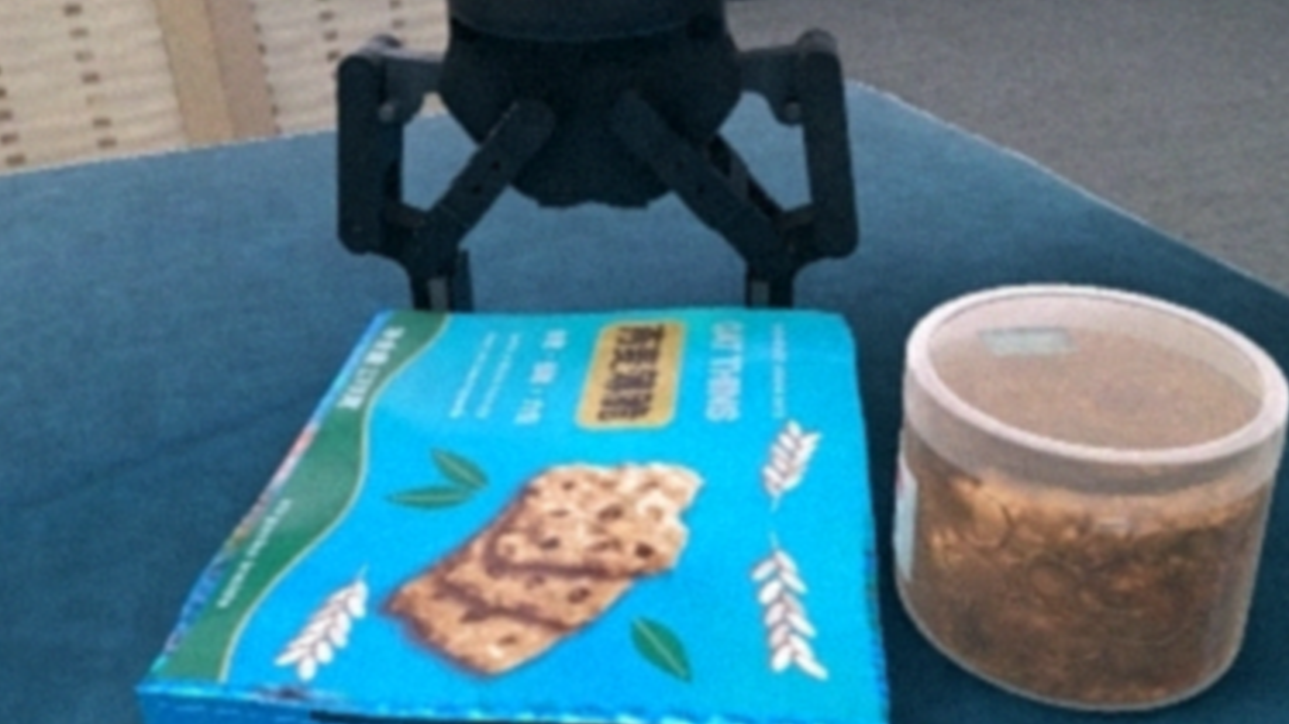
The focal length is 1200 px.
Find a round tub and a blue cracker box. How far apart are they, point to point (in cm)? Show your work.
Round tub: at (1163, 642), depth ≈ 25.8 cm
Blue cracker box: at (618, 563), depth ≈ 24.3 cm
Gap in the image plane ≈ 11.9 cm
Depth gap = 25.8 − 24.3 = 1.5 cm
Distance = √(gap in the image plane² + depth gap²) = √(11.9² + 1.5²) = 12.0 cm
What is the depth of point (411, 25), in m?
1.008
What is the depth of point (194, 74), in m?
0.905
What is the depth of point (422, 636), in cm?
22.9
